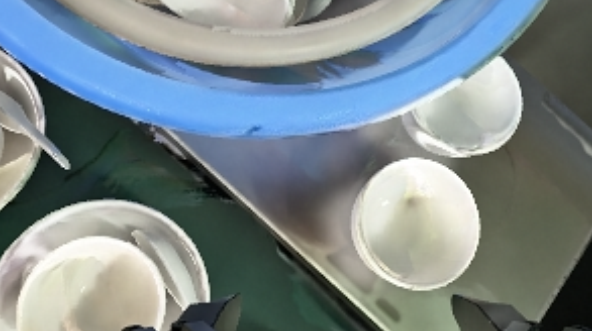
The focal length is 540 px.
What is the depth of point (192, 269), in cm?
31.0
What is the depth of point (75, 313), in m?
0.31
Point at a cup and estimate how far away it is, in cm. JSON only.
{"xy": [403, 208], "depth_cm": 33.6}
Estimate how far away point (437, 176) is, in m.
0.31
